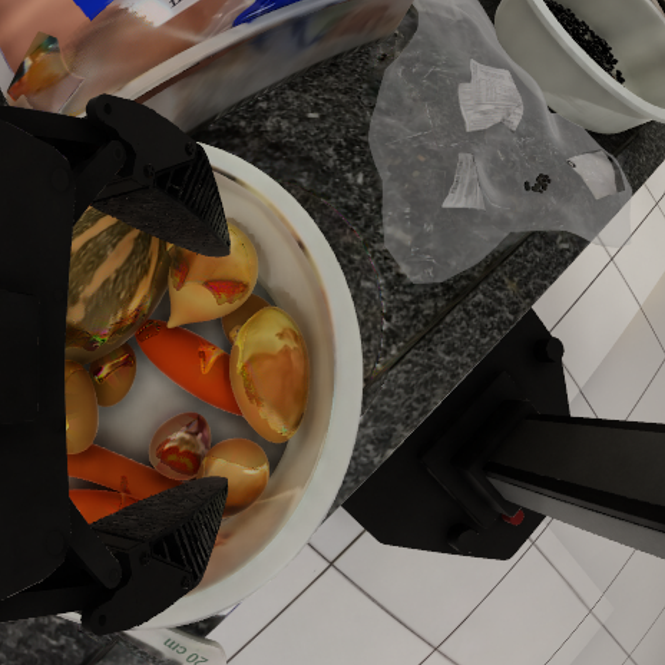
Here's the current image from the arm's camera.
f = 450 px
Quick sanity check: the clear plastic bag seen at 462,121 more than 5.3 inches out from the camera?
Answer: Yes.
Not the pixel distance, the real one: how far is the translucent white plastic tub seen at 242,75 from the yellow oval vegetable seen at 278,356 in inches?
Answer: 8.1
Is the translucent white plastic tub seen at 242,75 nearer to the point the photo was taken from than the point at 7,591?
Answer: No.
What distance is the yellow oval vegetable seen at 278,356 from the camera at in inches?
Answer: 9.2
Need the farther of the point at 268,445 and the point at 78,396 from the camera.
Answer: point at 268,445
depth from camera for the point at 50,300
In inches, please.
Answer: 2.8
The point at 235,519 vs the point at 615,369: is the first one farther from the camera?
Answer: No.
